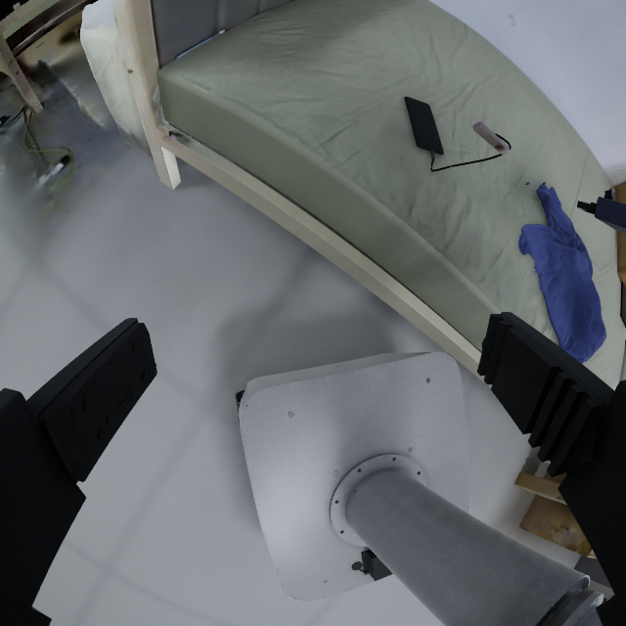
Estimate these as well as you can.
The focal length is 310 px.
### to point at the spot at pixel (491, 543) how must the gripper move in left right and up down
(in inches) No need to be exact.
9 inches to the right and 14 inches down

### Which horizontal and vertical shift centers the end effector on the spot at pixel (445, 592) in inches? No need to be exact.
7 inches to the right and 16 inches down

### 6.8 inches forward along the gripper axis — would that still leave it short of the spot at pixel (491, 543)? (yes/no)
No

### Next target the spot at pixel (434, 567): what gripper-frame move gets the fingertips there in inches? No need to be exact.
7 inches to the right, 16 inches down and 3 inches forward

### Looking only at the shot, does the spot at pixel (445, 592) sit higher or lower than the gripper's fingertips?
Lower

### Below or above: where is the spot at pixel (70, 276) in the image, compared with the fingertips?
Above

